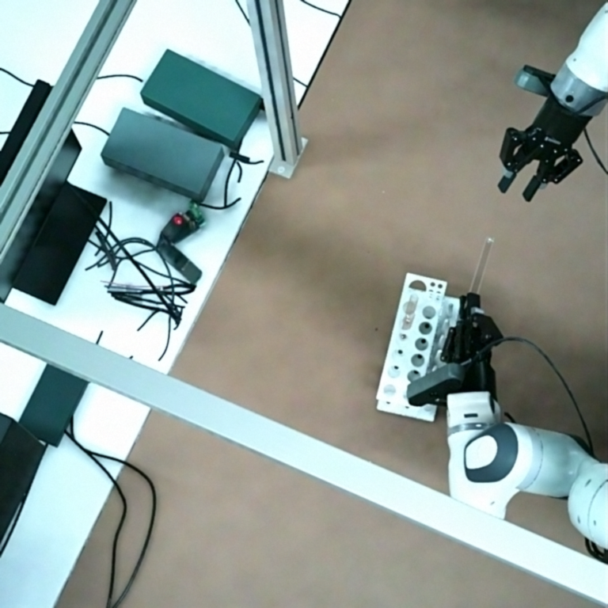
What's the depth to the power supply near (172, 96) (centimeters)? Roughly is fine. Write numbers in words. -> three hundred one centimetres
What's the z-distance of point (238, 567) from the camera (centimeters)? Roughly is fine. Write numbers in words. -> two hundred eighty-four centimetres
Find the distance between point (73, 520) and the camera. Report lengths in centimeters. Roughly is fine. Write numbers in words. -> two hundred eighty-eight centimetres
